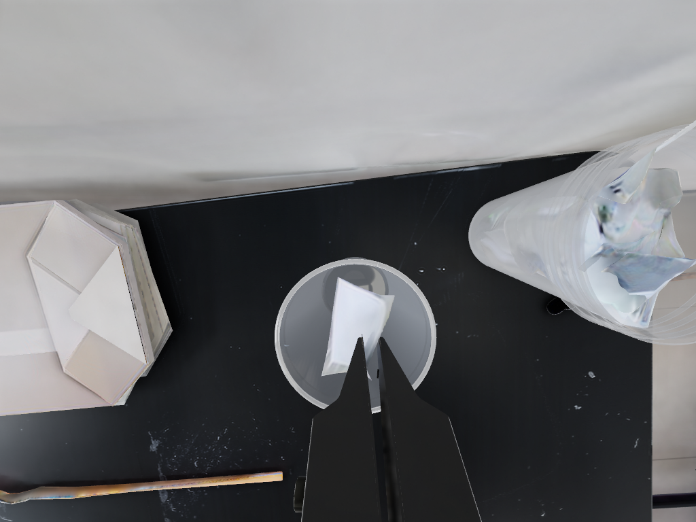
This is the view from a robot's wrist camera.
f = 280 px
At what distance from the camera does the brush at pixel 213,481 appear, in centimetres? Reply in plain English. The distance from the camera to the brush at pixel 213,481 is 26.7 centimetres.
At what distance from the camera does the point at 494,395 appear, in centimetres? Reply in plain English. The distance from the camera to the point at 494,395 is 26.7 centimetres.
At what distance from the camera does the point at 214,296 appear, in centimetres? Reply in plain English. The distance from the camera to the point at 214,296 is 25.6 centimetres.
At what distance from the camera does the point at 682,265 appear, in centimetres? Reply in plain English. The distance from the camera to the point at 682,265 is 11.8 centimetres.
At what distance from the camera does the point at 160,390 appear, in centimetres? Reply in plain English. The distance from the camera to the point at 160,390 is 26.6 centimetres.
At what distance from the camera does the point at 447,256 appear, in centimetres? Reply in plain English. The distance from the camera to the point at 447,256 is 25.2 centimetres.
